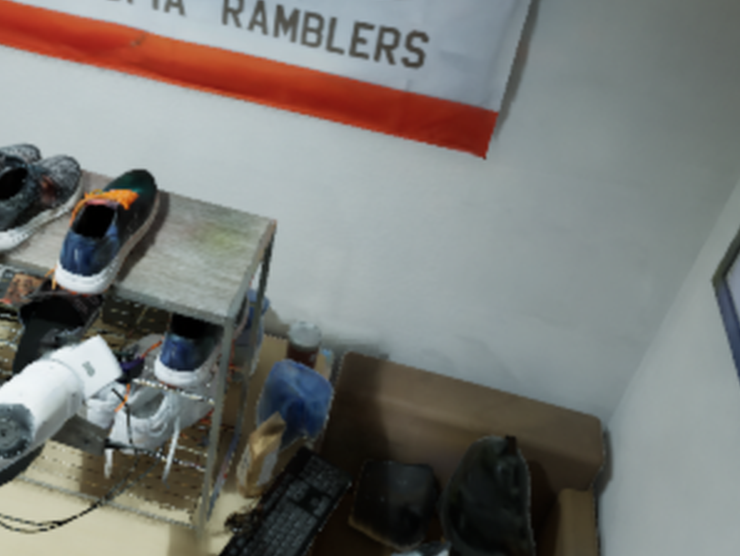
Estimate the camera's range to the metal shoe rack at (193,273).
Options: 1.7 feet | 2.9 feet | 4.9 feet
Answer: 4.9 feet
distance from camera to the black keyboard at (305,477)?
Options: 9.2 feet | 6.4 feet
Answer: 6.4 feet
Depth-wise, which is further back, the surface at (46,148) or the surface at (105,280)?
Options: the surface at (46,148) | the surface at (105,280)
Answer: the surface at (46,148)
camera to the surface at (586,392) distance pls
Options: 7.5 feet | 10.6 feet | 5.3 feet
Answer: 7.5 feet
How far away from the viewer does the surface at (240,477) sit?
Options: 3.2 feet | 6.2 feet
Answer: 6.2 feet
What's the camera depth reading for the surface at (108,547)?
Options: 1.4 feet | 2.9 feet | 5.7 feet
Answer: 5.7 feet
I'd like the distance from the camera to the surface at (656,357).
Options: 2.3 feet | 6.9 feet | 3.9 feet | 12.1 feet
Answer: 6.9 feet
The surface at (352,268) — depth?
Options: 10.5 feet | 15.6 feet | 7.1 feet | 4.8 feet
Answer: 7.1 feet
